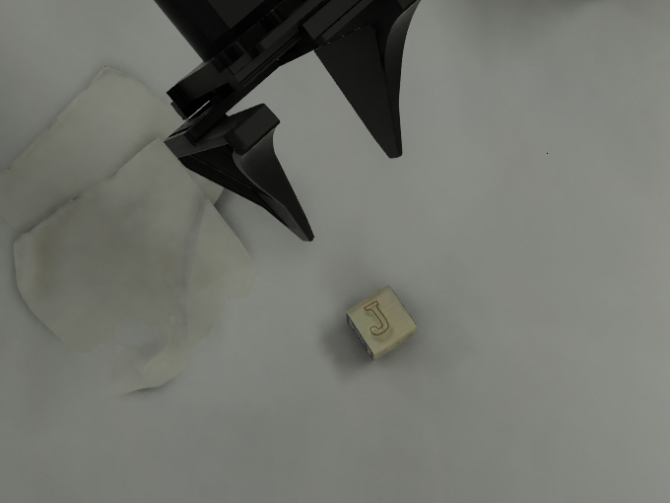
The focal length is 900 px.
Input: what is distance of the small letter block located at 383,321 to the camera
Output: roughly 0.499 m
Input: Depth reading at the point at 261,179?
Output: roughly 0.396 m
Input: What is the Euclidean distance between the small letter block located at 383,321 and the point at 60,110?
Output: roughly 0.246 m
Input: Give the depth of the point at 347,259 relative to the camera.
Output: roughly 0.539 m
